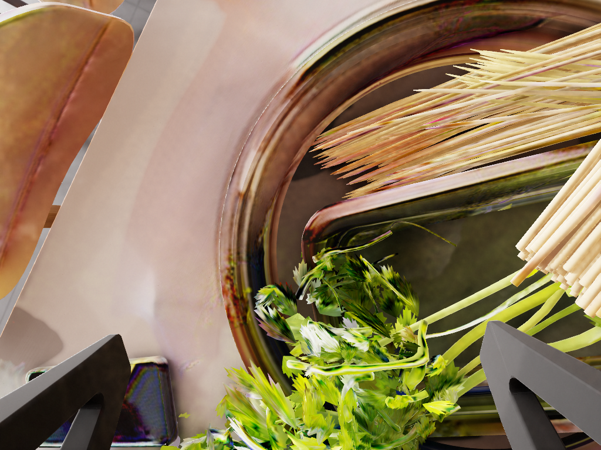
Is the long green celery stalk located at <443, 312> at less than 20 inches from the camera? Yes.
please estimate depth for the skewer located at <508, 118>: 9.4 inches.
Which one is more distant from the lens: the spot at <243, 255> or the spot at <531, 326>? The spot at <243, 255>.
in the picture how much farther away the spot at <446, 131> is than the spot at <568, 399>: 8.8 inches.
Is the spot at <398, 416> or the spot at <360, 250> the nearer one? The spot at <398, 416>.
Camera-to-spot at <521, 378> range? 3.5 inches.
